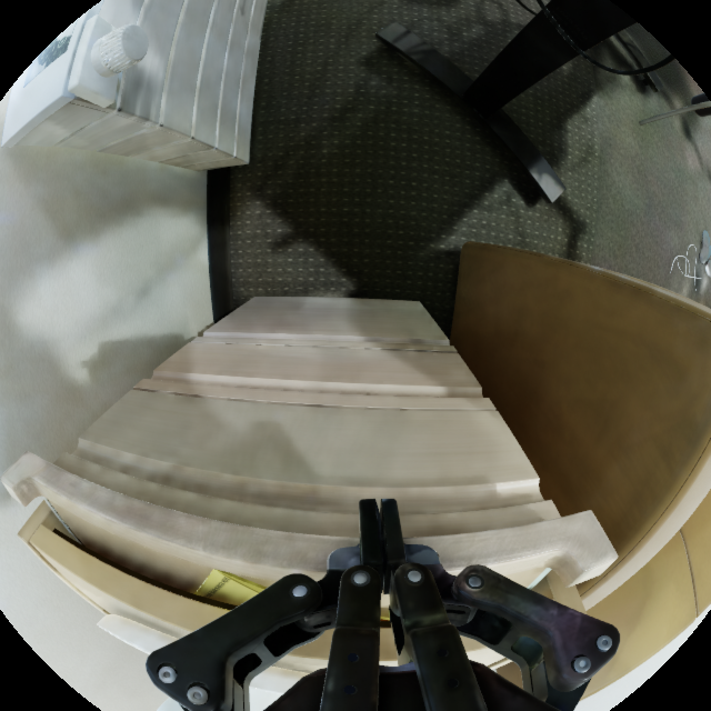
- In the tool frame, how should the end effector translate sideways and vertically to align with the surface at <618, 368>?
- 21.0 centimetres to the right / 4.4 centimetres up.
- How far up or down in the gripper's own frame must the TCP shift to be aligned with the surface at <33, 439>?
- 3.6 centimetres down.
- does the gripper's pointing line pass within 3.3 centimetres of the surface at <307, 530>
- Nope.
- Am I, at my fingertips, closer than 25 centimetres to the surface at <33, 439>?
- Nope.
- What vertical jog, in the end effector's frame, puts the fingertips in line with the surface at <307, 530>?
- 3.3 centimetres down.
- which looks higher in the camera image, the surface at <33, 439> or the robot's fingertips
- The surface at <33, 439>.
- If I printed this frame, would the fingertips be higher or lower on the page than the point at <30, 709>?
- Higher.
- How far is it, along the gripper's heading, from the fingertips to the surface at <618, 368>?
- 7.6 centimetres.
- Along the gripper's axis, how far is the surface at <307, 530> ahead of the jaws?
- 2.0 centimetres.
